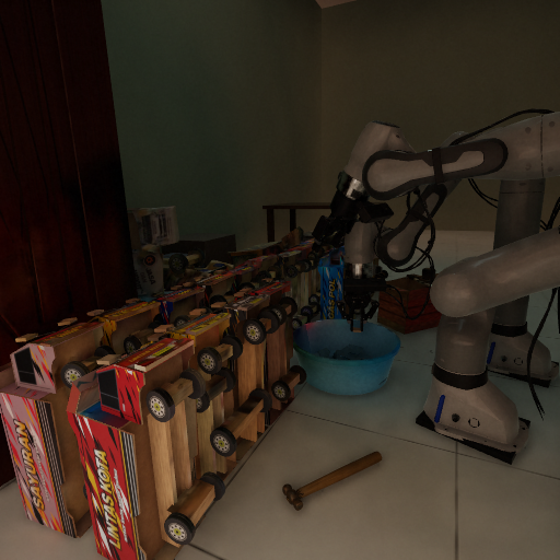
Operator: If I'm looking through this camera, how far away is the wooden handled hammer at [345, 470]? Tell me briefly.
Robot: 0.716 m.
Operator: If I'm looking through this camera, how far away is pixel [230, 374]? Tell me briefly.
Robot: 0.649 m.
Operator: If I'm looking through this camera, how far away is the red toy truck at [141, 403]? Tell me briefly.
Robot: 0.501 m.
